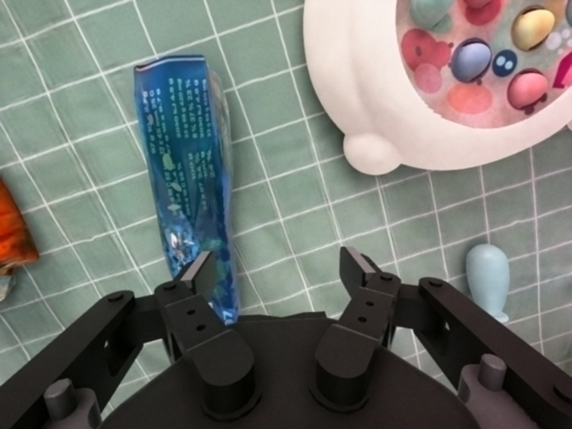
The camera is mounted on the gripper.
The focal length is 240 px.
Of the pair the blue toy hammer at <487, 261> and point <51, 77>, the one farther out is the blue toy hammer at <487, 261>.
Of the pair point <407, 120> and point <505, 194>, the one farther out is point <505, 194>.
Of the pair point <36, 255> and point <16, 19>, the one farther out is point <36, 255>.
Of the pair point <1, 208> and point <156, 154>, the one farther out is point <1, 208>.
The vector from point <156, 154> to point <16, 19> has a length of 153 millimeters.
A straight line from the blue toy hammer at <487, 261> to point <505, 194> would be 68 millimeters long.
